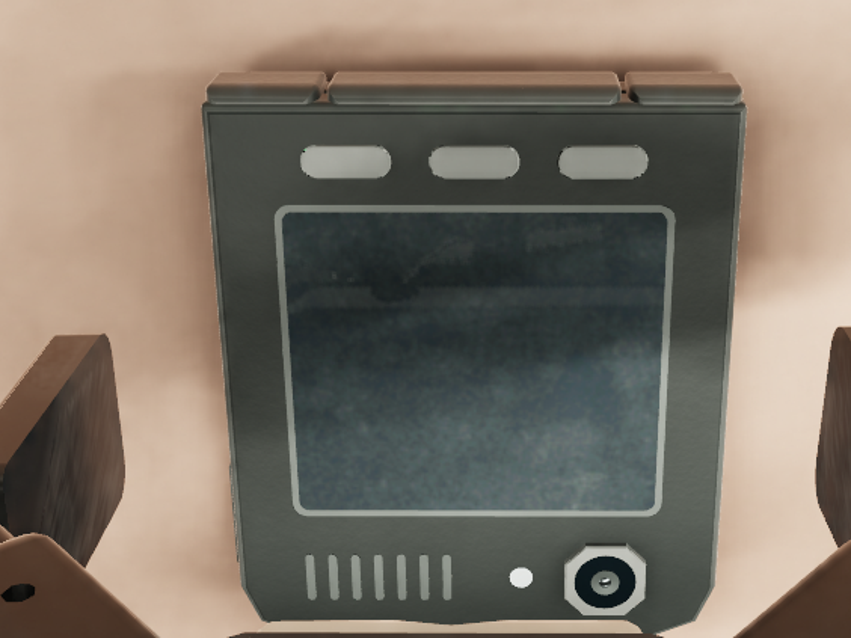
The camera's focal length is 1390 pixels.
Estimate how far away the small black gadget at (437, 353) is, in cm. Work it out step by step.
Actual size ~ 7.1 cm
Edge pixels: (221, 353), (730, 353)
Apparent size = 730 - 221 = 509 px
Distance from the camera = focal length * actual size / apparent size = 1390 * 7.1 / 509 = 19.4 cm
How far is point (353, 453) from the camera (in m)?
0.200
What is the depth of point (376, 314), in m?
0.192
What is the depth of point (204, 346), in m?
0.212
